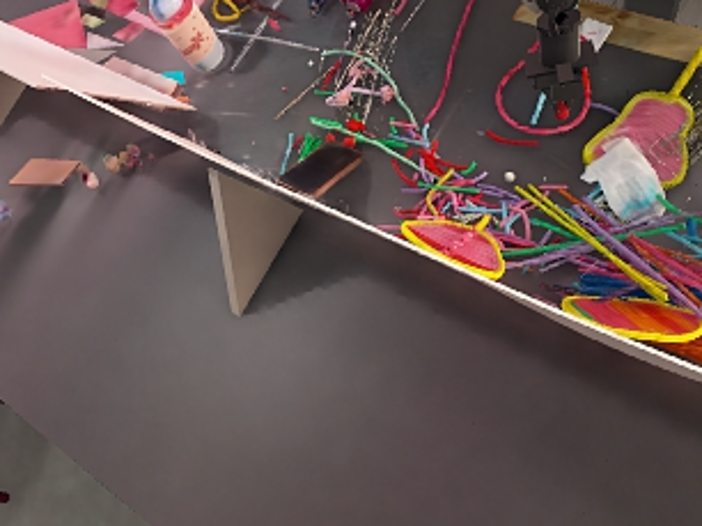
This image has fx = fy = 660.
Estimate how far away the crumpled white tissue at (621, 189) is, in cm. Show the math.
Physical span ≈ 8.9 cm
Edge pixels: (607, 204), (648, 163)
Span in pixels = √((648 − 607)² + (204 − 163)²) = 58 px
Distance = focal length × physical span ÷ span in pixels = 660 × 8.9 ÷ 58 = 101.3 cm
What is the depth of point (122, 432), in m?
1.289
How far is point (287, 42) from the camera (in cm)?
139.3
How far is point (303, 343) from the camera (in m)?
1.208
